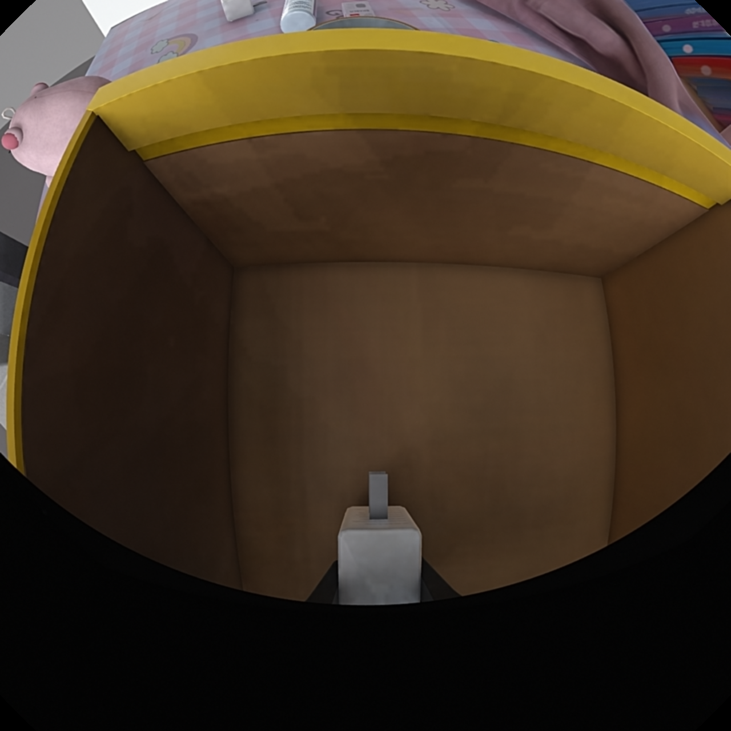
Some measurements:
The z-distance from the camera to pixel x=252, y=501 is 147 mm.
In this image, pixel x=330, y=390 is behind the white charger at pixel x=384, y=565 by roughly 61 mm.
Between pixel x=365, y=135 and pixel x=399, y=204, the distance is 36 mm.
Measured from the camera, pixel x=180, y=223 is 103 mm away.
